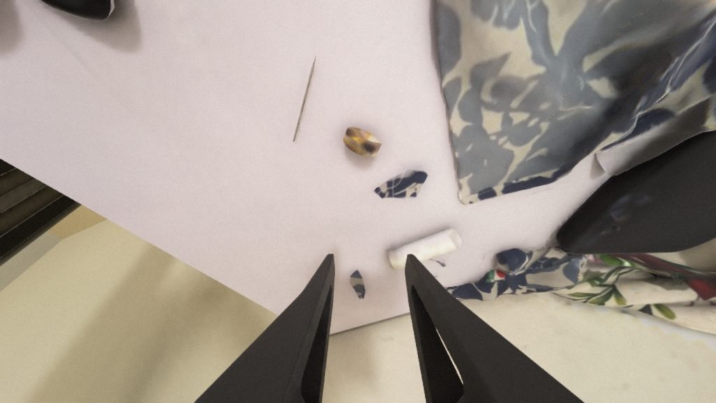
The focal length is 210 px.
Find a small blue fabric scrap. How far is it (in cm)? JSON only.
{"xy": [399, 189], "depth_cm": 13.5}
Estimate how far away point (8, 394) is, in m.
0.44
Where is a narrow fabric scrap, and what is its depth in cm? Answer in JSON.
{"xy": [358, 278], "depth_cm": 19.9}
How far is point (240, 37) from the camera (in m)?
0.08
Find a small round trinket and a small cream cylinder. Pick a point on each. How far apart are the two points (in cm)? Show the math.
Small round trinket: pixel (368, 146), depth: about 9.5 cm
Small cream cylinder: pixel (399, 254), depth: about 16.7 cm
Gap in the image plane: about 7.2 cm
Depth gap = 16.7 - 9.5 = 7.2 cm
Straight-line distance = sqrt(gap in the image plane^2 + depth gap^2) = sqrt(7.2^2 + 7.2^2) = 10.2 cm
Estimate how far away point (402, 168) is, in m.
0.13
